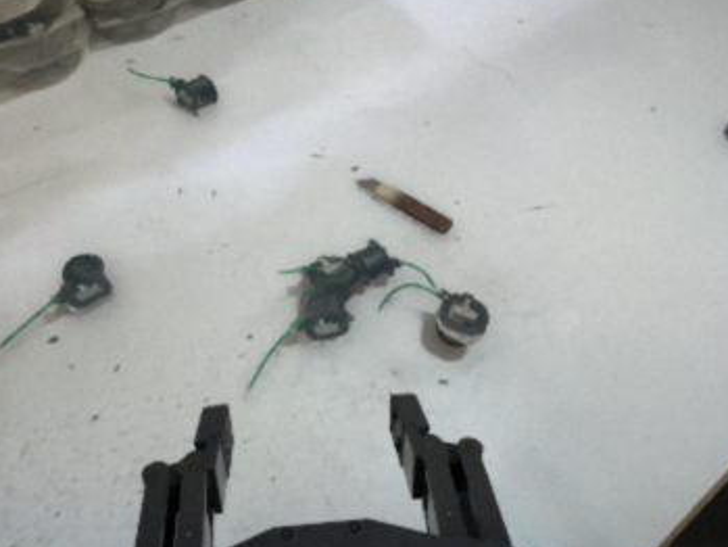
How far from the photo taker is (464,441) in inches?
5.91

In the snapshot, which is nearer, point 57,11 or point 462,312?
point 462,312

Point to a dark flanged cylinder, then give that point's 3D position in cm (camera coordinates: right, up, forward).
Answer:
[324,274], at (-3.2, -0.1, 37.0)

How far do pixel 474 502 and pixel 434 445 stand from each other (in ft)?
0.067

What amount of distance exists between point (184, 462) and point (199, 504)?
0.016 metres

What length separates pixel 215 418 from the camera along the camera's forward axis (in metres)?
0.155

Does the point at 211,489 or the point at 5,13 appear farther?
the point at 5,13

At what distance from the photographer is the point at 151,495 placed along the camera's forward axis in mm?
127

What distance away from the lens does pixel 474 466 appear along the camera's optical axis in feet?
0.465

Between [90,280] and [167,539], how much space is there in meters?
0.283

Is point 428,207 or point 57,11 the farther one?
point 57,11

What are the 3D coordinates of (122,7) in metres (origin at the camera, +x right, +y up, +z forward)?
(-0.302, 0.330, 0.573)

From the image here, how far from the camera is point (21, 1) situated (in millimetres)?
508

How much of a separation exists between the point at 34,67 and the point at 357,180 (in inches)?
15.46

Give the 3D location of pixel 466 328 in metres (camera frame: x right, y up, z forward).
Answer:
(0.072, -0.040, 0.362)

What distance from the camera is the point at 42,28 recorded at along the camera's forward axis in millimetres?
475

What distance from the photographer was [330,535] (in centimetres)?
11.6

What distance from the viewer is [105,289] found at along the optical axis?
36.9 centimetres
